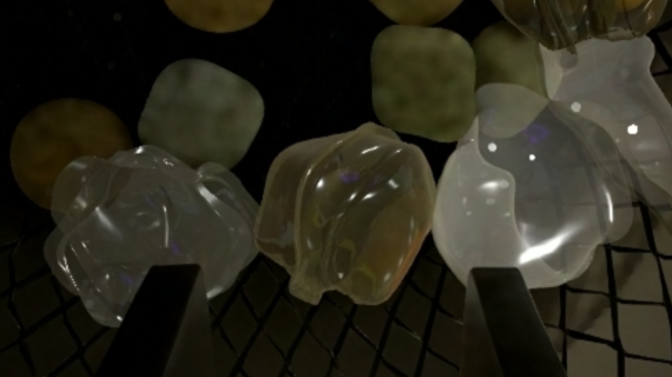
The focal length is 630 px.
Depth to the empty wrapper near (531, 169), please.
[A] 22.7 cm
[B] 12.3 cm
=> B
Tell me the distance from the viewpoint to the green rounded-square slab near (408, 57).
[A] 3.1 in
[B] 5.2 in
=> B
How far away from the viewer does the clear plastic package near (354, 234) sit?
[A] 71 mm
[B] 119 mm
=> B
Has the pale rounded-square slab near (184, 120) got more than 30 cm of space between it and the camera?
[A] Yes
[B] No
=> B
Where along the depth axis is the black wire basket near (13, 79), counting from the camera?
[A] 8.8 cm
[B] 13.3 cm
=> B
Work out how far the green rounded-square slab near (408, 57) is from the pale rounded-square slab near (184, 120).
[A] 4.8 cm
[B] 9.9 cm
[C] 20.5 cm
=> A
